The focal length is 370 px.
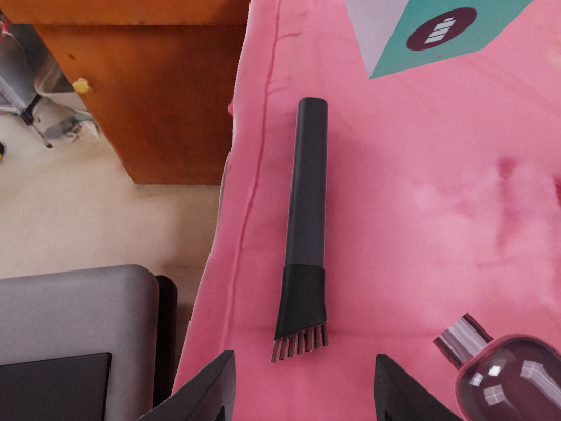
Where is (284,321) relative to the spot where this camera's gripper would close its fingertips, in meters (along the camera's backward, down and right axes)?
(-0.066, 0.006, -0.005)

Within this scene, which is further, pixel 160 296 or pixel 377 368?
pixel 160 296

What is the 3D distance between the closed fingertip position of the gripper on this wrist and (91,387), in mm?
463

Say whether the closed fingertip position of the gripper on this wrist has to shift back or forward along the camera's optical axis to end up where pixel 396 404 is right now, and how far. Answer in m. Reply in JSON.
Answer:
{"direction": "back", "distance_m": 0.026}

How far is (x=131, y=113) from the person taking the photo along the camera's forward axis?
0.666 m

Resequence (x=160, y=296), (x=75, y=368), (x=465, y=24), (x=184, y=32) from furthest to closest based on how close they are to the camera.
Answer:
(x=160, y=296) → (x=184, y=32) → (x=75, y=368) → (x=465, y=24)

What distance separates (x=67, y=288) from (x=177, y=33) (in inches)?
15.61

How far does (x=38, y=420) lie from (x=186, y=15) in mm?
525

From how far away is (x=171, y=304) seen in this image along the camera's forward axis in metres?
0.626

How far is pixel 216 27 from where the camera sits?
1.685ft

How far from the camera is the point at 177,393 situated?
3.09 inches

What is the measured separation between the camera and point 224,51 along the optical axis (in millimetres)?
545

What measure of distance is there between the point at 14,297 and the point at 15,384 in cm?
12.4

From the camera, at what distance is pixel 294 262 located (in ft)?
0.624

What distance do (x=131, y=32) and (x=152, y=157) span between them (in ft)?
0.954

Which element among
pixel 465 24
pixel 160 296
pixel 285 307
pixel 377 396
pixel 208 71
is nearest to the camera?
pixel 377 396

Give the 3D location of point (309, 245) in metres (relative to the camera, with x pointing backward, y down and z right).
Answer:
(-0.194, 0.019, 0.016)

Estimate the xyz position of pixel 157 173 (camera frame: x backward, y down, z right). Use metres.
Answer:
(-0.820, -0.082, -0.271)

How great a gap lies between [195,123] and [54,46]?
0.767 ft

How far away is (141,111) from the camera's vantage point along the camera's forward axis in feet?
2.167

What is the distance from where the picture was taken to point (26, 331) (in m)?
0.510

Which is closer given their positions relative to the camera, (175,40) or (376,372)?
(376,372)

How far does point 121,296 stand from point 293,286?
42.7 cm

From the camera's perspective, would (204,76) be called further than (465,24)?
Yes

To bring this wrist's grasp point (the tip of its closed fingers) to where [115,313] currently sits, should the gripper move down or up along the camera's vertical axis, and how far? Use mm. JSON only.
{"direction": "down", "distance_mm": 96}

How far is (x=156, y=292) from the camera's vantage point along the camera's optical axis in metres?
0.576

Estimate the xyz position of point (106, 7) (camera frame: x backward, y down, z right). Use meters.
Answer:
(-0.463, -0.251, -0.215)
